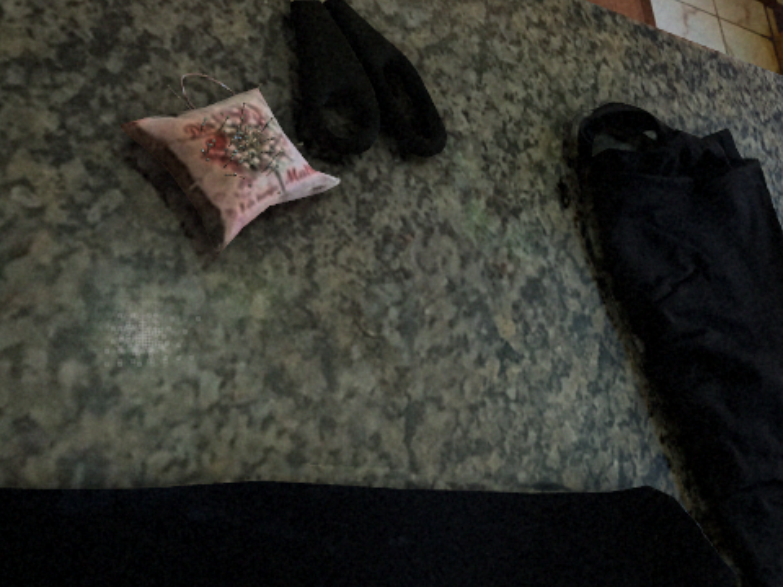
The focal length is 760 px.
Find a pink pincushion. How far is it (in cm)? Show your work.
Position in the image: (230, 193)
Edge pixels: (181, 188), (275, 117)
Size in the image = sqrt((275 - 181)**2 + (188 - 117)**2) = 118 px
Physical size ~ 5.3 cm
Depth = focal length * physical size / size in the image = 760 * 5.3 / 118 = 34.1 cm
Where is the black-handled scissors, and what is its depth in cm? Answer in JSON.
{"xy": [335, 67], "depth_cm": 39.6}
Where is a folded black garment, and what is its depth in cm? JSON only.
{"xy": [659, 229], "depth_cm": 49.7}
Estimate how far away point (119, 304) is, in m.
0.31
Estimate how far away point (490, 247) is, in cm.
43.8
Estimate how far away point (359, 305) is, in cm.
37.8
